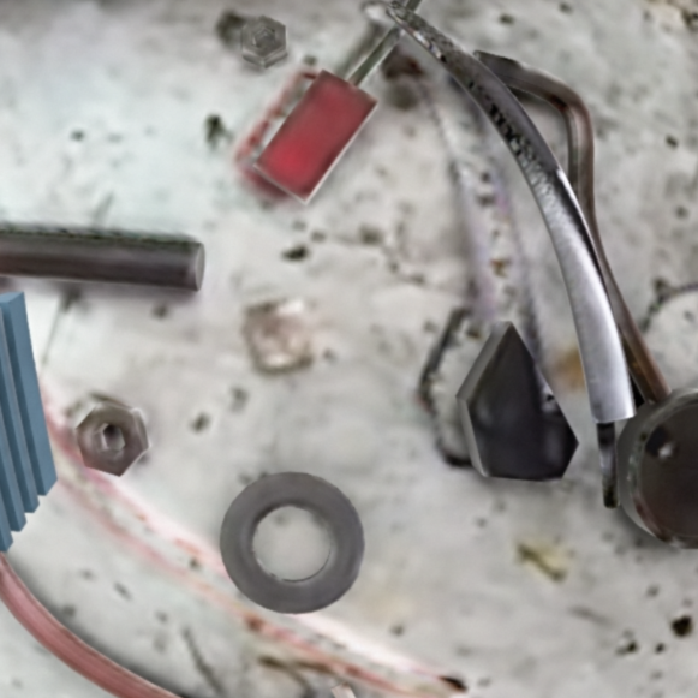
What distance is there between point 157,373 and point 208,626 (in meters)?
0.054

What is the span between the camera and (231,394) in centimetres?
15.1

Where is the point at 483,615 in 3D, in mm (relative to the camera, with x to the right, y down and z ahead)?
(28, 56, 153)

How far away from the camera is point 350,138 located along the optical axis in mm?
143

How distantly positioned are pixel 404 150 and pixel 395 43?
0.022m

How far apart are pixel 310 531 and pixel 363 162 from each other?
0.246 ft

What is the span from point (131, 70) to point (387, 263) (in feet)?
0.221

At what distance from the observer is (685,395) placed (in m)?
0.142

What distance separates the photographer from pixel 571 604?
15.4 centimetres

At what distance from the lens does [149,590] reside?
15.2cm

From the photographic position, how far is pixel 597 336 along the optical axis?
0.420 ft

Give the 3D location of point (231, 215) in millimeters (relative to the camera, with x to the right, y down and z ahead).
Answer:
(-24, -27, 150)

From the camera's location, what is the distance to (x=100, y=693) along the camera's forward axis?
15.2cm

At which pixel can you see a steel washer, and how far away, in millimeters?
[311, 600], 150 millimeters

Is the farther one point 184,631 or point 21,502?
point 184,631

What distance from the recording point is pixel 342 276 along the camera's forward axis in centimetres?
15.1
